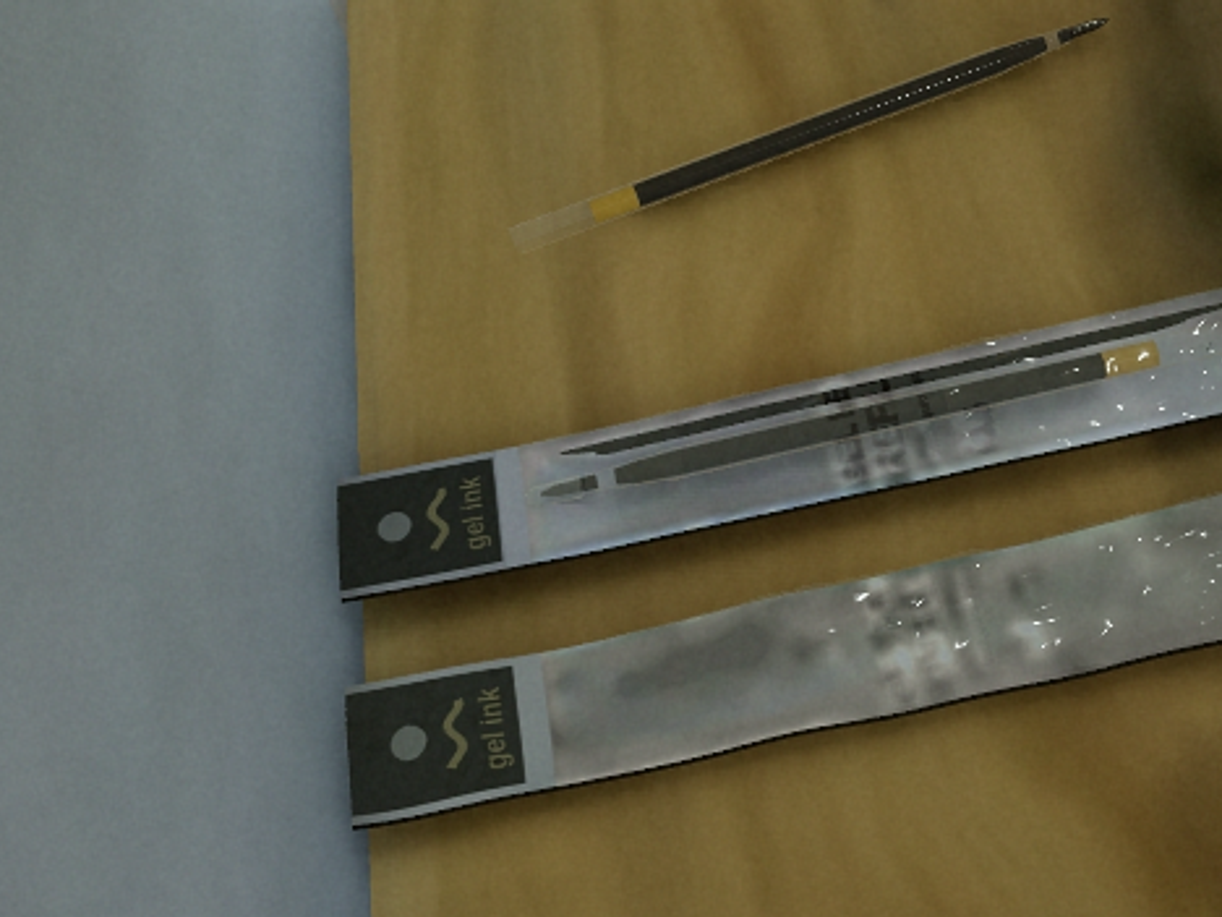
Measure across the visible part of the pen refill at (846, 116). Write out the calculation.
Physical size ≈ 12.9 cm
Edges: (514, 241), (1109, 19)
Size in pixels = sqrt((1109 - 514)^2 + (241 - 19)^2) = 635 px
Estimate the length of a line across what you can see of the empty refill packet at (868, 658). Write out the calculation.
Physical size ≈ 2.6 cm
Edges: (850, 577), (882, 720)
Size in pixels = sqrt((882 - 850)^2 + (720 - 577)^2) = 147 px
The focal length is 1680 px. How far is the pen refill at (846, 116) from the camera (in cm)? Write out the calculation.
Depth = focal length * physical size / size in pixels = 1680 * 12.9 / 635 = 34.1 cm
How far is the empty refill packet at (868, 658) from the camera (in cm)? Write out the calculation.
Depth = focal length * physical size / size in pixels = 1680 * 2.6 / 147 = 29.7 cm
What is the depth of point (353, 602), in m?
0.303
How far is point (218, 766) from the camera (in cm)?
22.6
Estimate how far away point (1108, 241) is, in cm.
31.5
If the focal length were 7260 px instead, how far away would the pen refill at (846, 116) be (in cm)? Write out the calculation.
Depth = focal length * physical size / size in pixels = 7260 * 12.9 / 635 = 147.5 cm
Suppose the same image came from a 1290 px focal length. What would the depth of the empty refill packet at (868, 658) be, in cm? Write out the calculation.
Depth = focal length * physical size / size in pixels = 1290 * 2.6 / 147 = 22.8 cm
